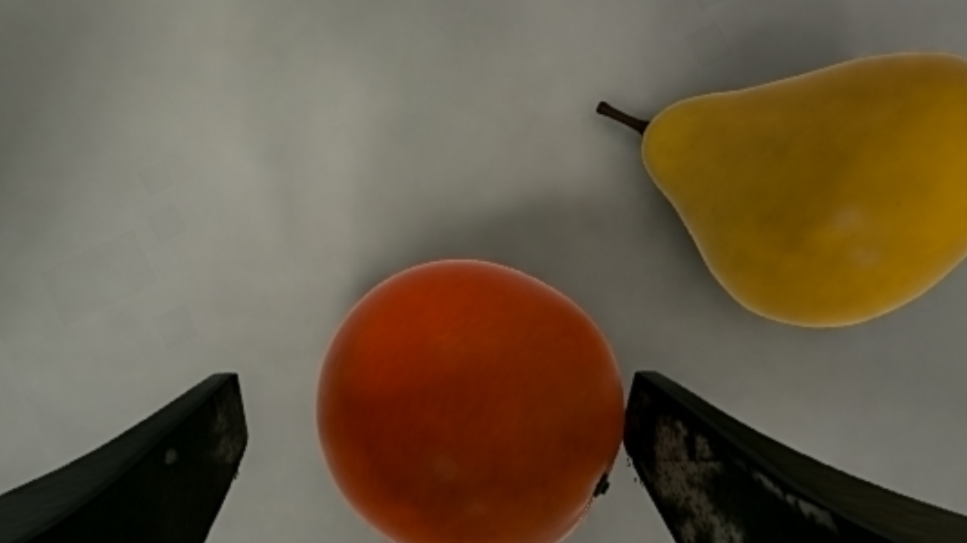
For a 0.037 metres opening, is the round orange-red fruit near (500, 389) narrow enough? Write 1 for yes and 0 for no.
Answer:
0
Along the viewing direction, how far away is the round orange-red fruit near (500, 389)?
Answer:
Approximately 0.087 metres.
